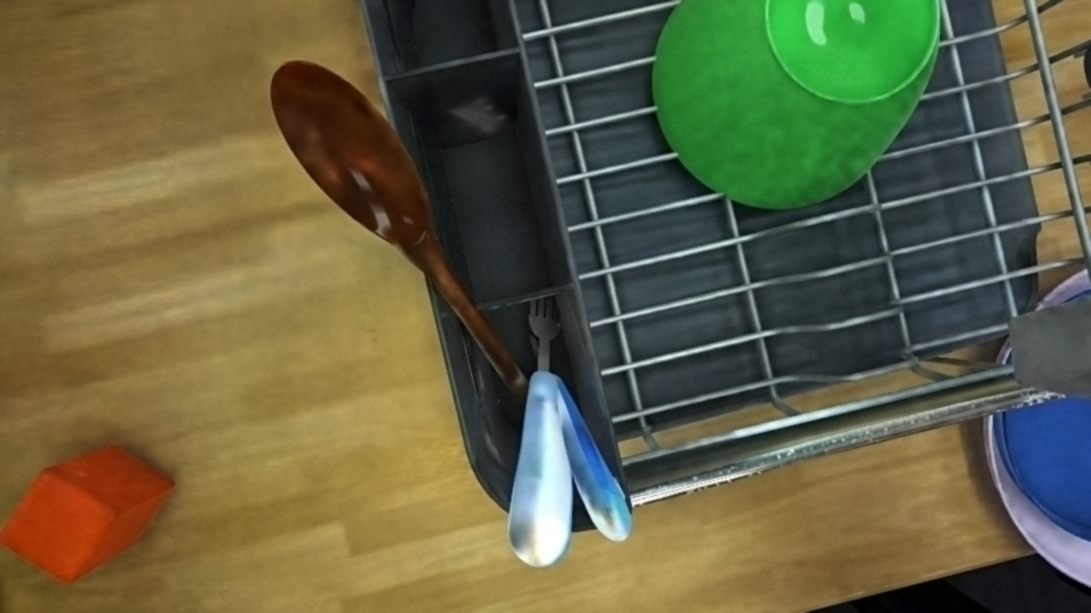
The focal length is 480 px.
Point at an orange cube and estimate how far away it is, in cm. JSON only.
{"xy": [68, 504], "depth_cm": 28.2}
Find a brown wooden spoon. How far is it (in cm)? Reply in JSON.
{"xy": [383, 186], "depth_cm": 15.5}
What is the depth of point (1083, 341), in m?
0.12
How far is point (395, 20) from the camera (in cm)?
23.8
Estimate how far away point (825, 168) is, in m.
0.26
